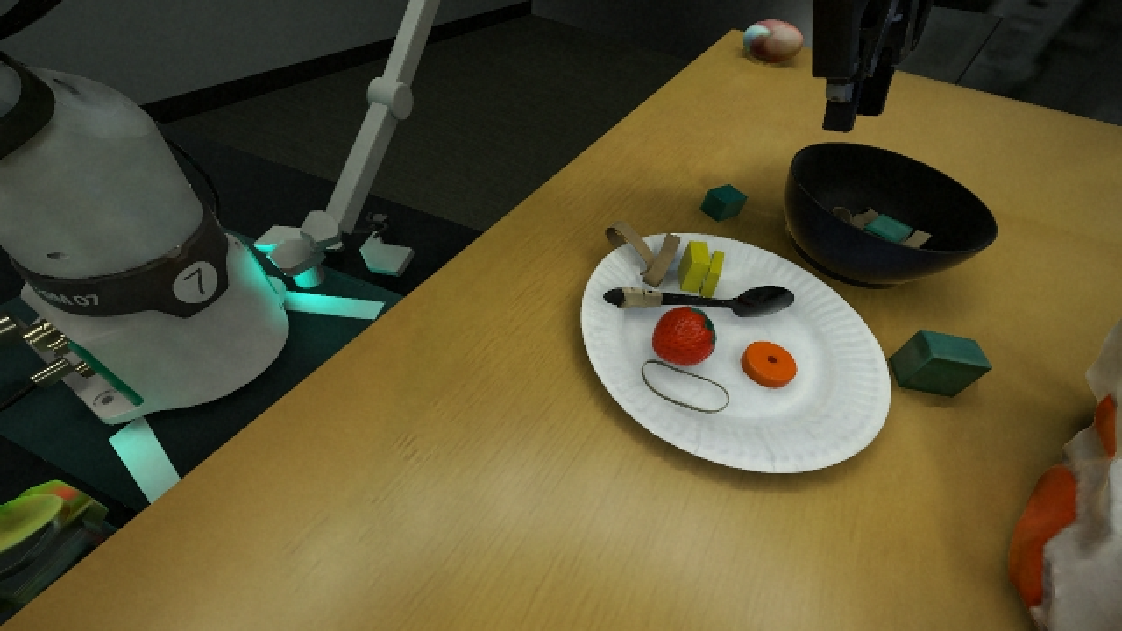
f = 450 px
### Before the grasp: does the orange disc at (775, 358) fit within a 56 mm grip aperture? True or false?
True.

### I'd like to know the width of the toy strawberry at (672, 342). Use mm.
43 mm.

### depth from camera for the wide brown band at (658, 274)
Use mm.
373 mm.

